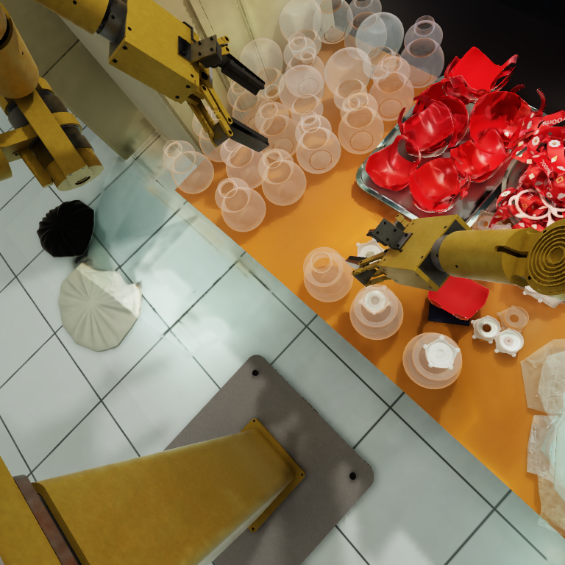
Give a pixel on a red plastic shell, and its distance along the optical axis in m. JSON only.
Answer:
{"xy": [426, 183], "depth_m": 0.805}

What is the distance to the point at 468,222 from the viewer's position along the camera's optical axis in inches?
30.13

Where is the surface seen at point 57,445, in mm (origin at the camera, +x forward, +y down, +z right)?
(1206, 496, -684)

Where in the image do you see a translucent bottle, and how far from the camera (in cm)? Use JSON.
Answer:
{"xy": [193, 173], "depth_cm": 90.9}

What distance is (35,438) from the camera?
1.23 m

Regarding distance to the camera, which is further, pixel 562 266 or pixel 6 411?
pixel 6 411

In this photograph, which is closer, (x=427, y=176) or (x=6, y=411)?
(x=427, y=176)

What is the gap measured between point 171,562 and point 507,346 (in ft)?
2.03

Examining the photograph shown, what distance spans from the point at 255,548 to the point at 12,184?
1556 millimetres

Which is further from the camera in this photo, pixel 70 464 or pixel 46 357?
pixel 46 357

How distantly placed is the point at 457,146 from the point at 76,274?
121.3 cm

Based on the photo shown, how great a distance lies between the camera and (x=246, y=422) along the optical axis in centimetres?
106.8

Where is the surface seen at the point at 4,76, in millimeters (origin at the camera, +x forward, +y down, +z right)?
(457, -238, -320)

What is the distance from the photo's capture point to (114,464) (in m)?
0.49

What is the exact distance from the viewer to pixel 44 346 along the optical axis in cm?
131.6

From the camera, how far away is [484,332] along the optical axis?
71.9 centimetres

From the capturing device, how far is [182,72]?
0.46 m

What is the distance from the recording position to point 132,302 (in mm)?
1259

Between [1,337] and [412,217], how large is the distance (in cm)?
139.7
